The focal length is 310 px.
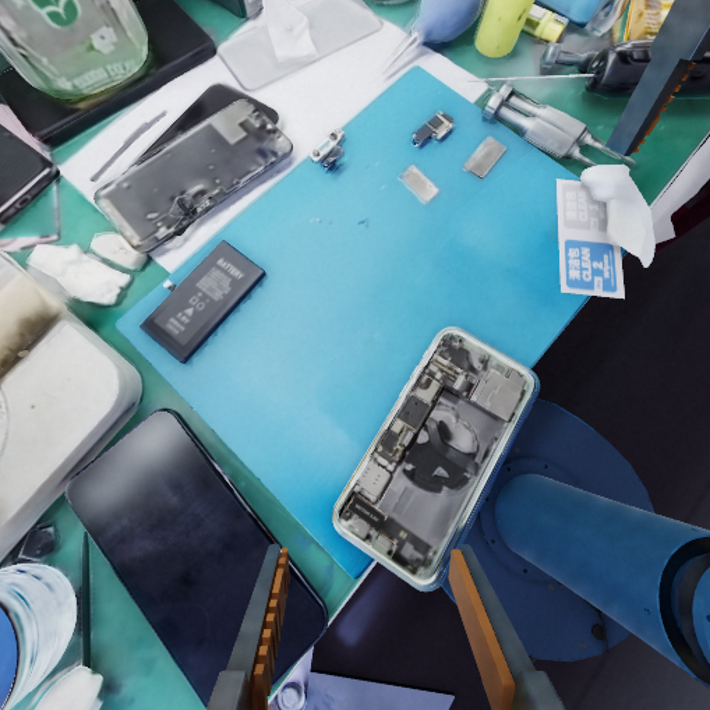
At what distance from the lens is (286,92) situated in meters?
0.261

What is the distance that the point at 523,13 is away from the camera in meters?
0.247

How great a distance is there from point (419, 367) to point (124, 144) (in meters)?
0.291

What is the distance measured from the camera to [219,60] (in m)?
0.266

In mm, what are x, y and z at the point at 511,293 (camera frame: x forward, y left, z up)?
(226, -111, 44)

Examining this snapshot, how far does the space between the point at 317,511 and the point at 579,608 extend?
845 millimetres

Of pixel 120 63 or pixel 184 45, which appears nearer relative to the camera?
pixel 120 63

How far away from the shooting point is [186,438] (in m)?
0.189

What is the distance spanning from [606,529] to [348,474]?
48.4 cm

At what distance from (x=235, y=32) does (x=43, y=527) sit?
0.412 meters

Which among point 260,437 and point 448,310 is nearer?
point 260,437

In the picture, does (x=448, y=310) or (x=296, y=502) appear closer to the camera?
(x=296, y=502)

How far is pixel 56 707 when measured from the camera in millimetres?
153

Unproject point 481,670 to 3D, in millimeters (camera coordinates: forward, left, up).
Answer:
(90, -35, -89)

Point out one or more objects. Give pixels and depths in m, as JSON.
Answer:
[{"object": "blue repair mat", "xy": [346, 307], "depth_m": 0.219}, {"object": "translucent rounded rectangle", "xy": [343, 16], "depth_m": 0.280}]

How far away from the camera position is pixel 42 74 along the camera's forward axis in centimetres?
21.4

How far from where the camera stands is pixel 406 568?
0.610 ft

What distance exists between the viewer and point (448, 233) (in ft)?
0.770
